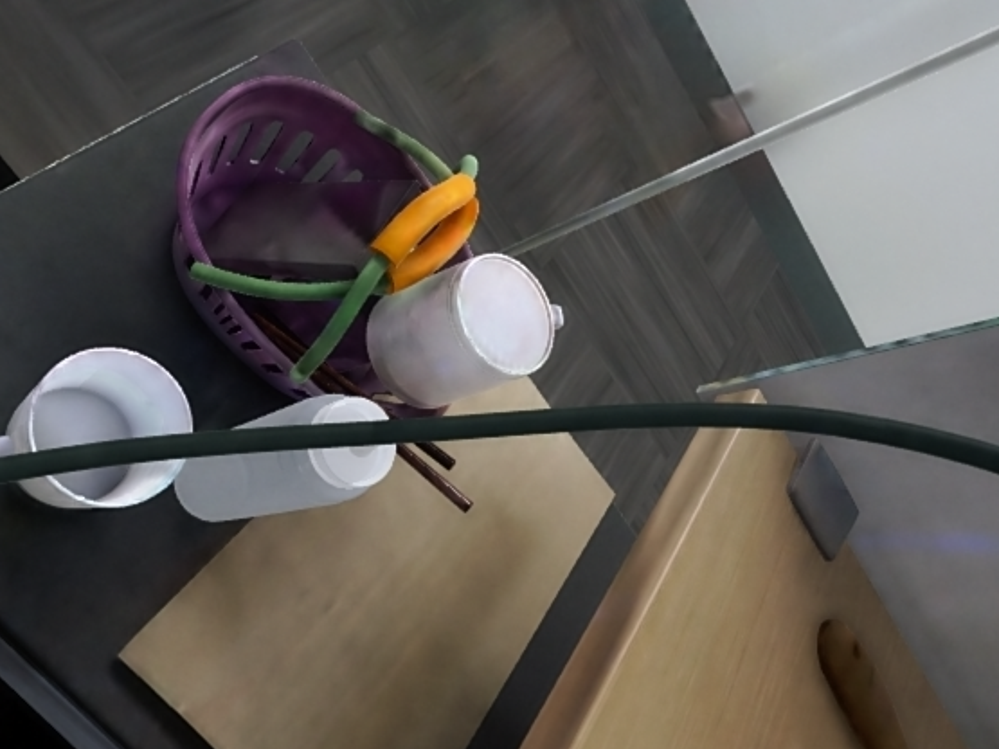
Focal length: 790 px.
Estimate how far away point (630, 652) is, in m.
0.34
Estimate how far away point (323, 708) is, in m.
0.48
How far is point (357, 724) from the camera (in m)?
0.50
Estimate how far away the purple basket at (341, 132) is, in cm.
45.9
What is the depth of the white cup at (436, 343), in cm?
44.6
